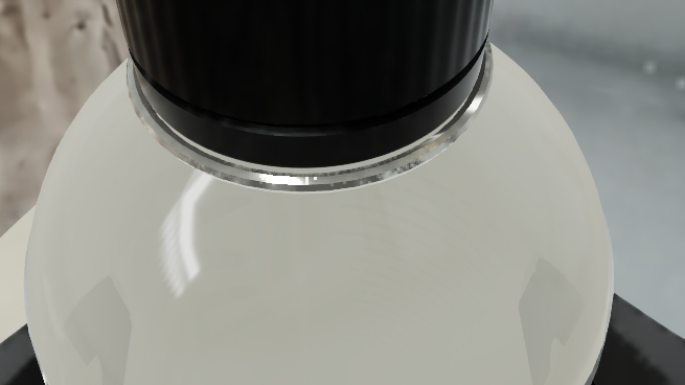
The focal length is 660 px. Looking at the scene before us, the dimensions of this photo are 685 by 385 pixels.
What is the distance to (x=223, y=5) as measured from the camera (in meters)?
0.04

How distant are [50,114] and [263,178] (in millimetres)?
1517

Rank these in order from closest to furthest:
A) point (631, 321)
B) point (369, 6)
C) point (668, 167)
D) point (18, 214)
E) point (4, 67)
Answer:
point (369, 6), point (631, 321), point (668, 167), point (18, 214), point (4, 67)

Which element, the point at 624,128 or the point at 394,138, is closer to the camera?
the point at 394,138

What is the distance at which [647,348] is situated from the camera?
76mm

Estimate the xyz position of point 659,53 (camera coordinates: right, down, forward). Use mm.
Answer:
(184, -81, 390)

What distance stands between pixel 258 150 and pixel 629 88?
1.251ft

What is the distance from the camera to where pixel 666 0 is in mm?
365

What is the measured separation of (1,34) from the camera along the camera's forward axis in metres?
1.57

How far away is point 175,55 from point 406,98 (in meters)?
0.02

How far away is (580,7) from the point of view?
383 millimetres

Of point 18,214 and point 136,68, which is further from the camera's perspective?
point 18,214

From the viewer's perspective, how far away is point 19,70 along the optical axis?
1.50 metres

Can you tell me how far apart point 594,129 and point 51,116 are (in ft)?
4.30

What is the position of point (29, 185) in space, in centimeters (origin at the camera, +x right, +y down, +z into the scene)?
(-63.0, -1.4, 130.3)

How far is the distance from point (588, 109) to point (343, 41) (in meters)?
0.36

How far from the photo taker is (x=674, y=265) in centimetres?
31.5

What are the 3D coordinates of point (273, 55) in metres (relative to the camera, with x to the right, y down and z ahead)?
(-0.004, -0.009, 0.042)

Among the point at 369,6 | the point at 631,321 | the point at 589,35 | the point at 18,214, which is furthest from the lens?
the point at 18,214

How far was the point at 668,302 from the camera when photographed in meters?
0.30

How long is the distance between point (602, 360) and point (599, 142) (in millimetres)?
299

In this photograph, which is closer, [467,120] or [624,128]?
[467,120]

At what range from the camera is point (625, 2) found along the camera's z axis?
0.37m
